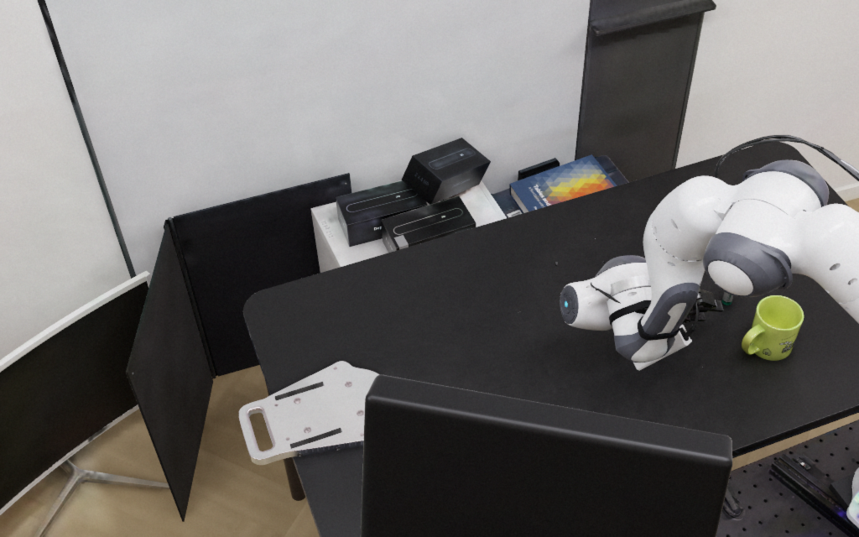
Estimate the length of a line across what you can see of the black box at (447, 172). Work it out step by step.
Actual size ≈ 12.5 cm
Opposite edges: (436, 146), (456, 194)
Size in pixels = √((456 − 436)² + (194 − 146)²) = 52 px
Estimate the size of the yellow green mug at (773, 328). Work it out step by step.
Actual size ≈ 12.5 cm
Opposite edges: (762, 358), (785, 297)
Size in pixels = √((785 − 762)² + (358 − 297)²) = 65 px
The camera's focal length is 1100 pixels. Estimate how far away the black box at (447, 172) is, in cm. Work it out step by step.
Distance from the camera = focal length × actual size ÷ size in pixels = 1100 × 12.5 ÷ 52 = 264.4 cm
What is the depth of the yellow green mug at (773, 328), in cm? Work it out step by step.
Distance from the camera = focal length × actual size ÷ size in pixels = 1100 × 12.5 ÷ 65 = 211.5 cm
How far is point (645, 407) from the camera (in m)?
2.056
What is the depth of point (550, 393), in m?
2.082
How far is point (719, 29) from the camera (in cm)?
278.4
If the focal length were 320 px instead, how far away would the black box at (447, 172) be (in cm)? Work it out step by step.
Distance from the camera = focal length × actual size ÷ size in pixels = 320 × 12.5 ÷ 52 = 76.9 cm
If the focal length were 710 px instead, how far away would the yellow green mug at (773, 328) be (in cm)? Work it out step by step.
Distance from the camera = focal length × actual size ÷ size in pixels = 710 × 12.5 ÷ 65 = 136.5 cm
